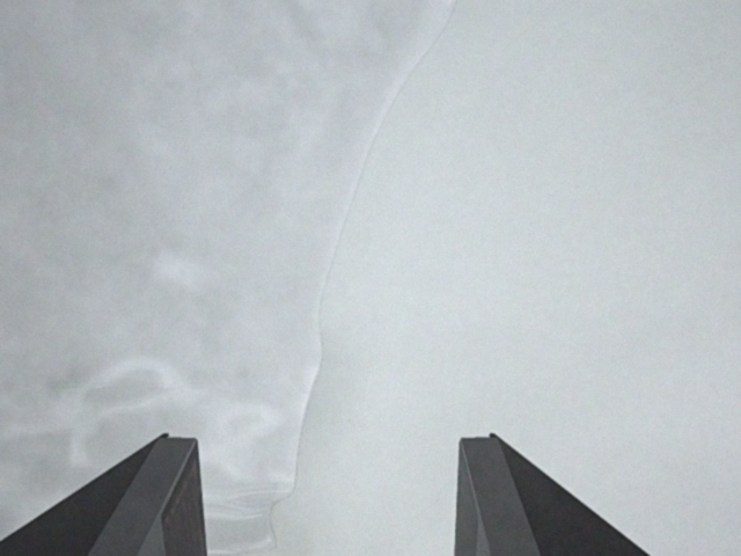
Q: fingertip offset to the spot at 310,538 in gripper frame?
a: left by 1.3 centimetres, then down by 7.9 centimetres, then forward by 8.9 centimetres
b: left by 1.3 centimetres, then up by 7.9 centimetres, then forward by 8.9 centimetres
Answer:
a
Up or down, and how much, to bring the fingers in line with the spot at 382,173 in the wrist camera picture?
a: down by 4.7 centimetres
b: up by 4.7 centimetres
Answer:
b
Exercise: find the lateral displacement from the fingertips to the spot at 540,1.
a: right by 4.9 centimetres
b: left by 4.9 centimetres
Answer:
a
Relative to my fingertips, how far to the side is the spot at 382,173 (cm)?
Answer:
Right by 1.0 centimetres.
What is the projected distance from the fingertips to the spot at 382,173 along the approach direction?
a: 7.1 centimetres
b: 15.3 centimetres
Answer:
a
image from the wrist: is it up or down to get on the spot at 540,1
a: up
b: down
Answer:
a
